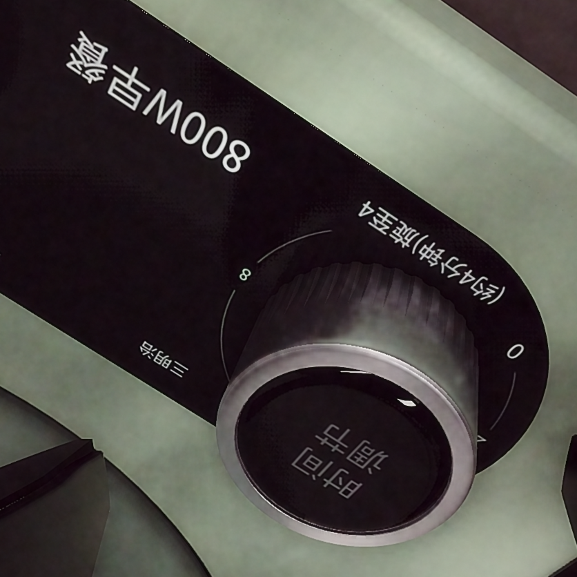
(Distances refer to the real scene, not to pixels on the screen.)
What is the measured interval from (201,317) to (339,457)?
32 mm

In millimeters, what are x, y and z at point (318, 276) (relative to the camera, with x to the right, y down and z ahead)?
(4, -2, 93)

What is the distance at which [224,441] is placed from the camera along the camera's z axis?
87mm

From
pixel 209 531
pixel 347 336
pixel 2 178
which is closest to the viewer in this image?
pixel 347 336

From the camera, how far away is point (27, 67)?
0.091 metres

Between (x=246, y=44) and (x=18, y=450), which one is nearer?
(x=246, y=44)

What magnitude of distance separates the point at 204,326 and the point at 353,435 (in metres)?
0.033

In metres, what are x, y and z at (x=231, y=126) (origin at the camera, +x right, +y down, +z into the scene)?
(-0.007, -0.021, 0.089)

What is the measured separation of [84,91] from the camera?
3.57 inches

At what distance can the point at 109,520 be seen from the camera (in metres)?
0.122

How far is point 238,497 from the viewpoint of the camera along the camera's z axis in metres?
0.121

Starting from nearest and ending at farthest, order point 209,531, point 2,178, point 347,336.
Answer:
point 347,336 < point 2,178 < point 209,531

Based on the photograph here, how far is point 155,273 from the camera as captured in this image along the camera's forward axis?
4.01 inches

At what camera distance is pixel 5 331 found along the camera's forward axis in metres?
0.114

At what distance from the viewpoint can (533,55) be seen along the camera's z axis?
0.426ft

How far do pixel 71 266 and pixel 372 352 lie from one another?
0.170 ft

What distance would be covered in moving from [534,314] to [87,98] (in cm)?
6.5

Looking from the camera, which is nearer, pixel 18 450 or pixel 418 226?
pixel 418 226

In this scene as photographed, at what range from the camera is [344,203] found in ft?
0.296

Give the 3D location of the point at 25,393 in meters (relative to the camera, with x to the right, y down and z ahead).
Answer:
(-0.046, 0.018, 0.120)

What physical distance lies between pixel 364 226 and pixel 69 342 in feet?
0.175

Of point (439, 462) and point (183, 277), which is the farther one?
point (183, 277)
